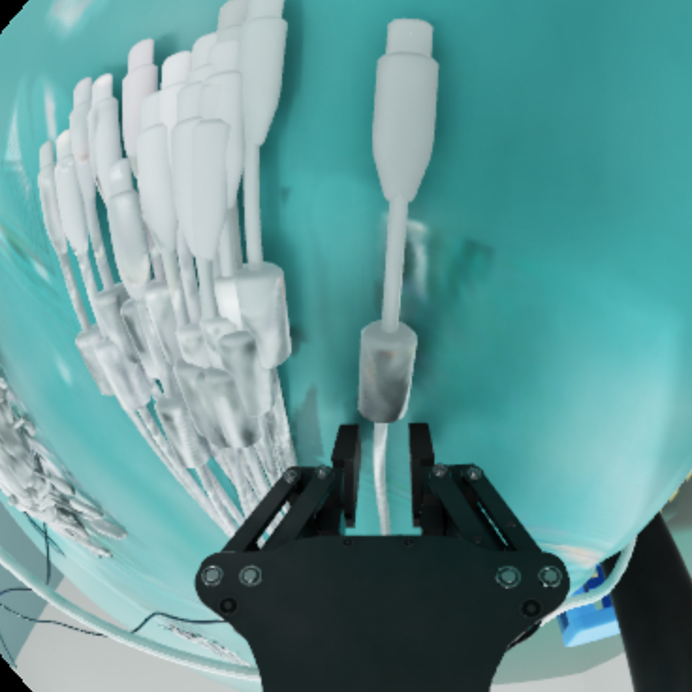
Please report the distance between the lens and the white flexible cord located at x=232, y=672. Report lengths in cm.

about 12.7 cm

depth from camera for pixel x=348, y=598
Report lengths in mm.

about 62 mm

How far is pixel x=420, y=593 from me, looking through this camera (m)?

about 0.061 m

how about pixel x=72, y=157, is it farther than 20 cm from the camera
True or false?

false

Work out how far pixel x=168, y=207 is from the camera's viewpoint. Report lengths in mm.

about 89 mm

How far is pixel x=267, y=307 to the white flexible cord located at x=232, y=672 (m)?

about 0.202 m

